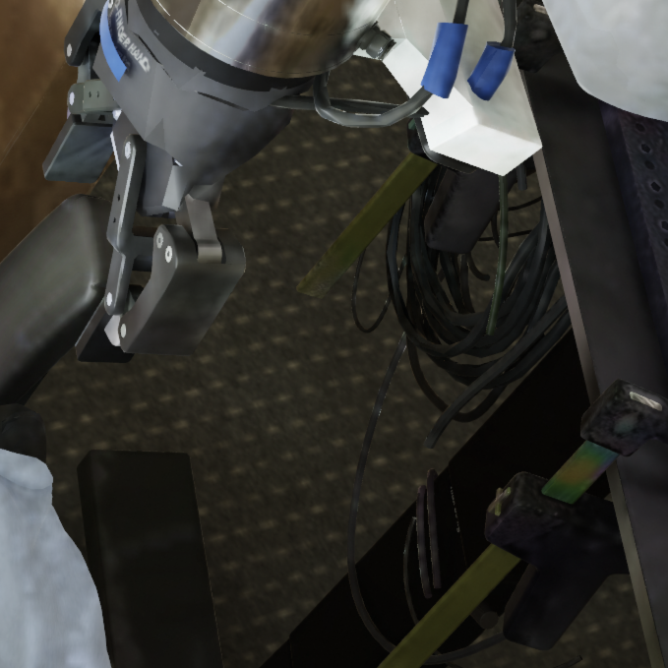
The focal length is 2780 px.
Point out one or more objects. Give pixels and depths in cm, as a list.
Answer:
- cord [504,184]: 150.1 cm

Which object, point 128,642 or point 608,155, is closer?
point 608,155

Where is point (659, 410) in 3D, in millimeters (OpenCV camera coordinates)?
(154, 36, 1321)

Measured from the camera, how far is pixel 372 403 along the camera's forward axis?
2.321 meters

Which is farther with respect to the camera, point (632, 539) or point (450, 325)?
point (450, 325)

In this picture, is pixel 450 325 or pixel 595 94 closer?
pixel 595 94

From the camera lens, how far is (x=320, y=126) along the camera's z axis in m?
2.483

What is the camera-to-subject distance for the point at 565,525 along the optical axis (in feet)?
4.500

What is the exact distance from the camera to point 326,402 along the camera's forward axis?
2298mm

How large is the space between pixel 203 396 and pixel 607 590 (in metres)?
0.382

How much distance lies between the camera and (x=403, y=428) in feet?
7.619

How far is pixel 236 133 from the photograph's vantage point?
960 millimetres

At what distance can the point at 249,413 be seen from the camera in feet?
7.387

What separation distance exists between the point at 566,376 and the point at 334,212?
91.1 centimetres

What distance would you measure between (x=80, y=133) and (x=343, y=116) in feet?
0.528

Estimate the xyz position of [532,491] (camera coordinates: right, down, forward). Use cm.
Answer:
(9.8, 7.7, 136.9)

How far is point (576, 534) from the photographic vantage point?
4.514 ft

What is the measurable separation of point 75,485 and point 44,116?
637 mm
